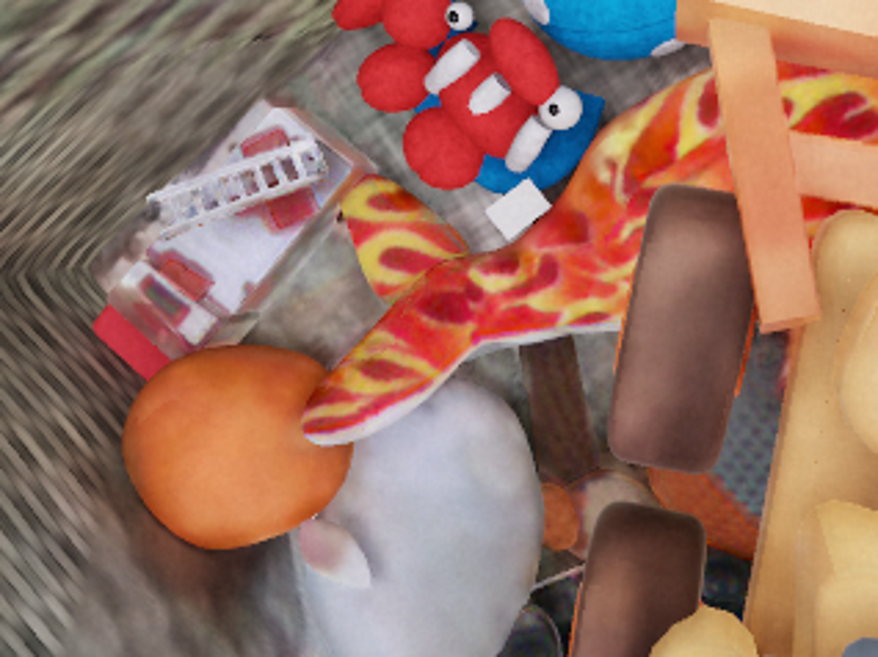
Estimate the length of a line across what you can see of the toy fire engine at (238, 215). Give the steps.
Actual span ≈ 11.8 cm
Edge pixels: (119, 355), (322, 118)
Span in the image = √((322 − 119)² + (355 − 118)²) = 312 px
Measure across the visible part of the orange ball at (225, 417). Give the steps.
Actual span ≈ 7.1 cm
Edge pixels: (203, 351), (267, 538)
Span in the image = √((267 − 203)² + (538 − 351)²) = 198 px
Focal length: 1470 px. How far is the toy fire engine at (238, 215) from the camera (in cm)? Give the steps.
Distance = focal length × actual span / span in the image = 1470 × 11.8 / 312 = 55.6 cm
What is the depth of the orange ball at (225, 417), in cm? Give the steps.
Distance = focal length × actual span / span in the image = 1470 × 7.1 / 198 = 52.7 cm
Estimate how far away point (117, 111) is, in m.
0.500
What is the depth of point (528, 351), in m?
0.555
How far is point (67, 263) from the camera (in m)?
0.578
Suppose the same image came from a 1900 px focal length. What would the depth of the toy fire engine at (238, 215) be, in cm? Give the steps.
Distance = focal length × actual span / span in the image = 1900 × 11.8 / 312 = 71.9 cm
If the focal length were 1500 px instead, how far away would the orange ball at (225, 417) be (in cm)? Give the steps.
Distance = focal length × actual span / span in the image = 1500 × 7.1 / 198 = 53.8 cm
